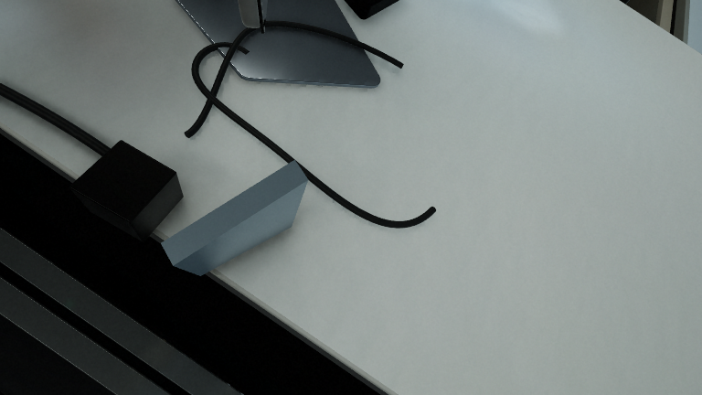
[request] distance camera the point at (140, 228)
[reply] 24.5 centimetres
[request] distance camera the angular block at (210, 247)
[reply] 22.5 centimetres
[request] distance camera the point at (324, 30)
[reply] 39.2 centimetres
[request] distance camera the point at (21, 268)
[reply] 37.4 centimetres
